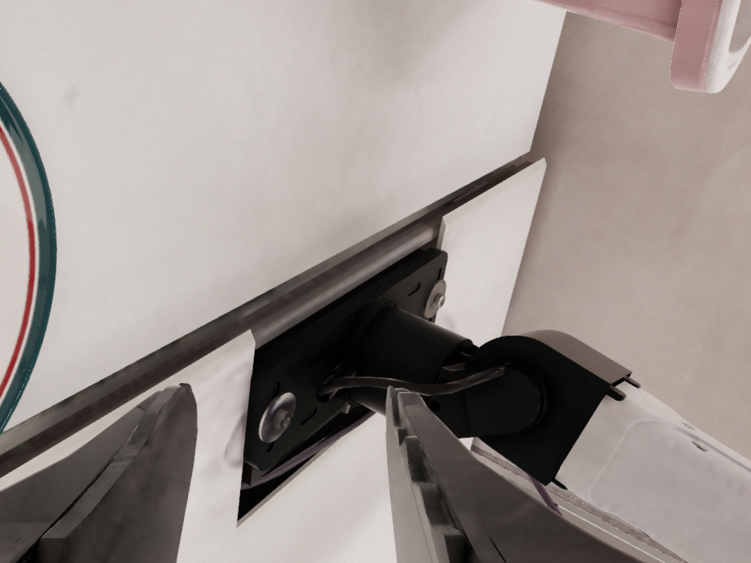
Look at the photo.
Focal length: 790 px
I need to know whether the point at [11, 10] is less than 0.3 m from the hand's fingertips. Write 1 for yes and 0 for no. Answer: 1
